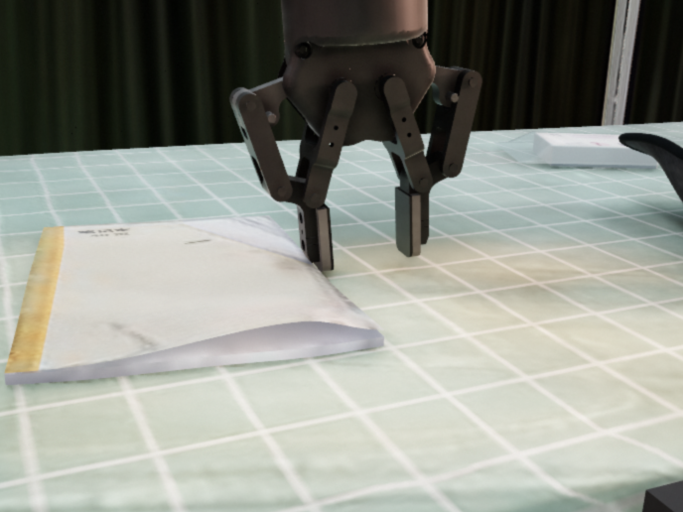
Given the point at 21,2 and the notebook at 230,305, the farther one from the lens is the point at 21,2.
The range from the camera to the point at 611,7 is 51.9 inches.
From the lens, the point at 167,84 is about 41.1 inches away.
